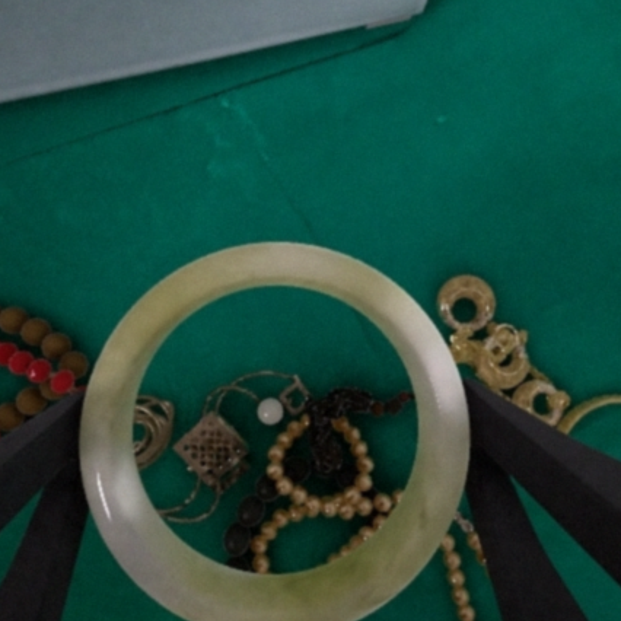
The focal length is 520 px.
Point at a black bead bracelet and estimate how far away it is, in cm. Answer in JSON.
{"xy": [236, 544], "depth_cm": 22.0}
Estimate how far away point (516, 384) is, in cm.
23.7
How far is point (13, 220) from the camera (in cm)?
24.8
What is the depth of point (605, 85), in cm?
26.6
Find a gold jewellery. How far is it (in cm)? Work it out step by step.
Position in the image: (486, 356)
Edge pixels: (441, 288), (555, 423)
Size in the image = sqrt((555 - 441)^2 + (423 - 288)^2) = 177 px
Actual size ≈ 7.9 cm
Depth = focal length * actual size / size in the image = 520 * 7.9 / 177 = 23.2 cm
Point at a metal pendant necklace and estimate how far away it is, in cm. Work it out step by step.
Position in the image: (209, 477)
Edge pixels: (195, 472), (237, 432)
Size in the image = sqrt((237 - 195)^2 + (472 - 432)^2) = 58 px
Actual size ≈ 2.4 cm
Depth = focal length * actual size / size in the image = 520 * 2.4 / 58 = 21.5 cm
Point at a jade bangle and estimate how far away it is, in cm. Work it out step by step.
Position in the image: (228, 602)
Edge pixels: (134, 581), (415, 300)
Size in the image = sqrt((415 - 134)^2 + (581 - 300)^2) = 397 px
Actual size ≈ 7.7 cm
Depth = focal length * actual size / size in the image = 520 * 7.7 / 397 = 10.1 cm
